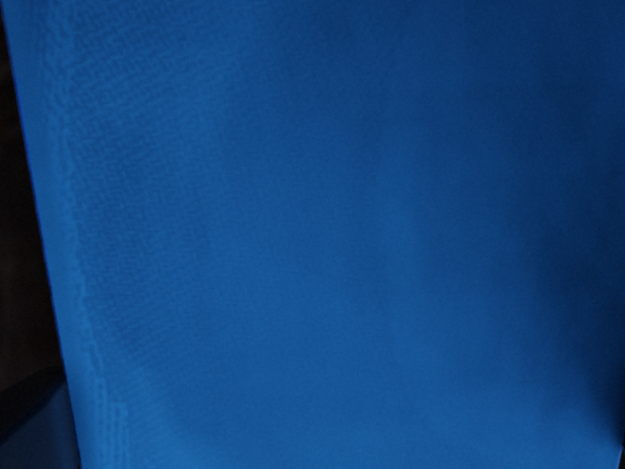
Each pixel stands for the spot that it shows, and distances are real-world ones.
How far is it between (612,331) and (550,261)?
0.013 m

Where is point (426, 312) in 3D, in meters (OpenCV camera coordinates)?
(0.014, 0.010, 0.101)

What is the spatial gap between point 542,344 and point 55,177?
6.3 cm

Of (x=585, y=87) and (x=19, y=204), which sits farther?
(x=19, y=204)

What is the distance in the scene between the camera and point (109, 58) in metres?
0.088

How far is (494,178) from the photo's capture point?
96 millimetres

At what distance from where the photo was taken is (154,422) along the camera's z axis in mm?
103

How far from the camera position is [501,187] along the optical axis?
96mm

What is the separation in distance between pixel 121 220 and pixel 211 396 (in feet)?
0.086

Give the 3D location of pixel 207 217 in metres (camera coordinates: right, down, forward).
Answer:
(-0.013, -0.002, 0.095)

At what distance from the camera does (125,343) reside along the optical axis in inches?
3.91

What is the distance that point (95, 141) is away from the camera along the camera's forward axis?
91 mm

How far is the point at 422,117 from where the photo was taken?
9.3 centimetres

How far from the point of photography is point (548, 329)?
0.103 metres

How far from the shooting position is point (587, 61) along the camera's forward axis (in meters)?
0.093

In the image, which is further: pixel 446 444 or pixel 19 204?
pixel 19 204

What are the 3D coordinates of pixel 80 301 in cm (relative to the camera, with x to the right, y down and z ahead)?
(-2.9, 0.8, 9.7)

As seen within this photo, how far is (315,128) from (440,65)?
15mm

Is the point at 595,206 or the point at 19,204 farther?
the point at 19,204

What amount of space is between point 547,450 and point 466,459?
0.011 m

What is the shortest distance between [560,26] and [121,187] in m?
0.052
